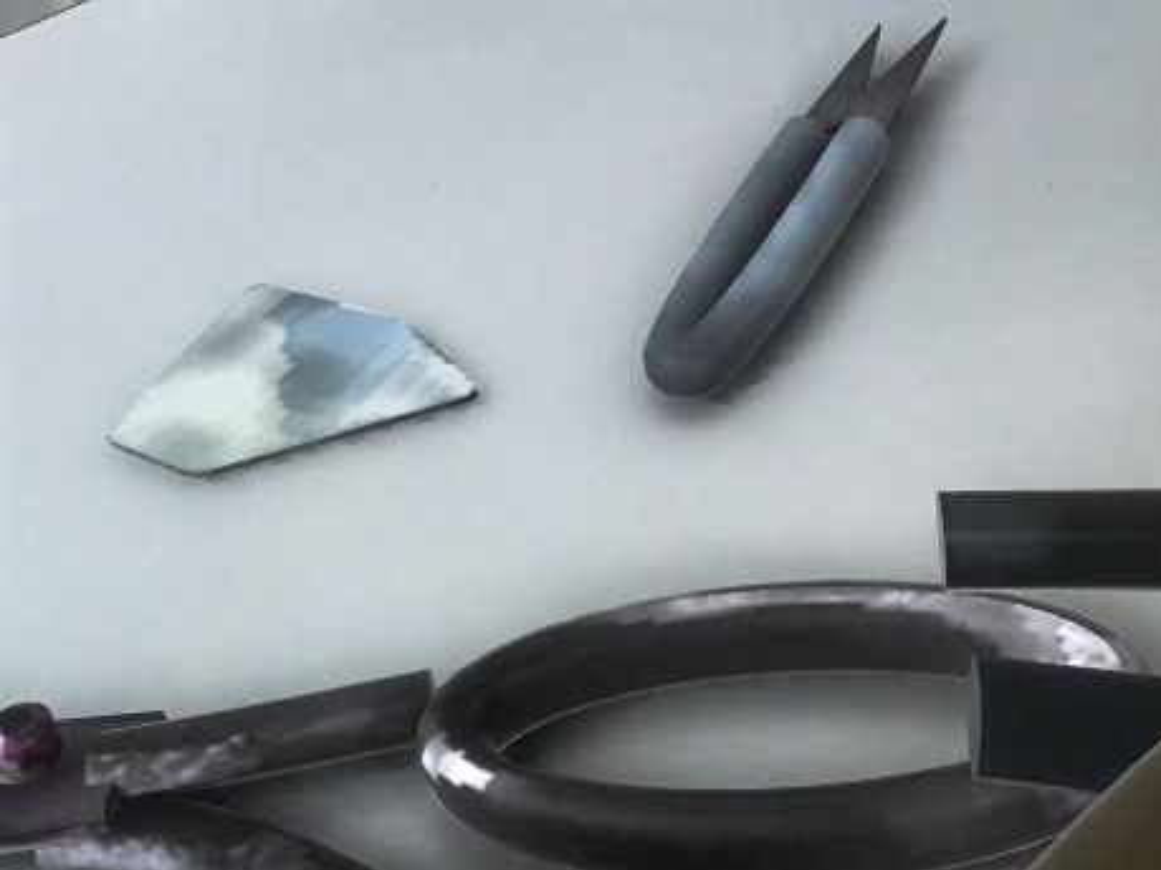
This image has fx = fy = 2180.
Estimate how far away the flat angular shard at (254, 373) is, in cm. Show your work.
Physical size ≈ 4.9 cm
Opposite edges: (121, 412), (414, 328)
Size in pixels = sqrt((414 - 121)^2 + (412 - 328)^2) = 305 px
Distance = focal length * physical size / size in pixels = 2180 * 4.9 / 305 = 35.0 cm
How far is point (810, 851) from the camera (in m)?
0.24
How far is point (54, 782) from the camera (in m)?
0.27
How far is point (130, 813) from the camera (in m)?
0.27
